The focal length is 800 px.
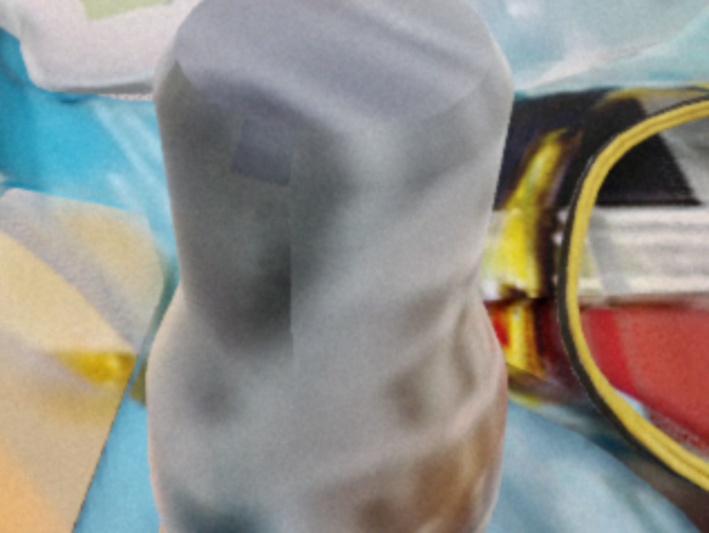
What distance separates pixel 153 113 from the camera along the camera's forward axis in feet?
0.813

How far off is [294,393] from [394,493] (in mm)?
15

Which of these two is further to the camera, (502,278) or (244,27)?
(502,278)

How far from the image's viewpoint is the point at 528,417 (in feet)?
0.577

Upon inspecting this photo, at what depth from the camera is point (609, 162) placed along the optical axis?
0.202 meters

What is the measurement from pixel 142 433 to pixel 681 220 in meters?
0.136

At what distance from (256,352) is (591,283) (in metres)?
0.130

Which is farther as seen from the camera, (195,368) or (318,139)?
(195,368)

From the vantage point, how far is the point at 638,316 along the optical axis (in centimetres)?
18.0

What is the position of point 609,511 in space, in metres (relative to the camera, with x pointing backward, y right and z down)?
(-0.161, 0.051, 0.049)

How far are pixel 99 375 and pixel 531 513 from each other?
9.7cm

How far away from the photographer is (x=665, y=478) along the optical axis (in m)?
0.160

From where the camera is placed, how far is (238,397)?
0.072 metres

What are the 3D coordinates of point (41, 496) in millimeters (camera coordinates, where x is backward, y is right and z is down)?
(-155, -63, 46)

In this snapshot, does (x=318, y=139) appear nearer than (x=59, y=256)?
Yes

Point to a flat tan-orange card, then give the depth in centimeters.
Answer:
[27, 399], 17.0 centimeters

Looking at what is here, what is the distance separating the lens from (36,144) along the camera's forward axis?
0.772 ft

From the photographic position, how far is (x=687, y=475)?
0.454ft
